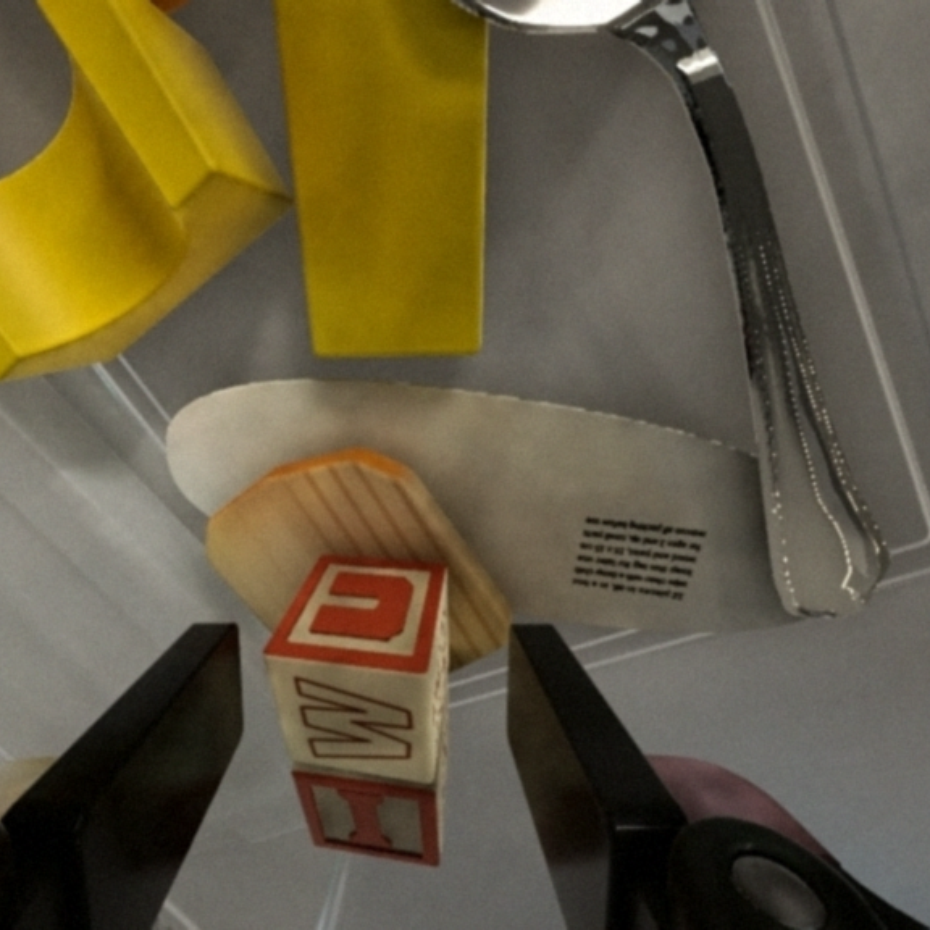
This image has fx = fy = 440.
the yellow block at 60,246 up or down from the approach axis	up
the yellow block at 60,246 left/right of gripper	left
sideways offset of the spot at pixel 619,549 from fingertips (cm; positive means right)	5
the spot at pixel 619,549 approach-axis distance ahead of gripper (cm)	2
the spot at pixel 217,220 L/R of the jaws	left
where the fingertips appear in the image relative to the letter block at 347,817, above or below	above
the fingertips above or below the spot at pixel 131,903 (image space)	above
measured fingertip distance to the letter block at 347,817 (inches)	2
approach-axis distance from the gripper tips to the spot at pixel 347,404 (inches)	1
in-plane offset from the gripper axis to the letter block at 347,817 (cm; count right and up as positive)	(-1, -4)
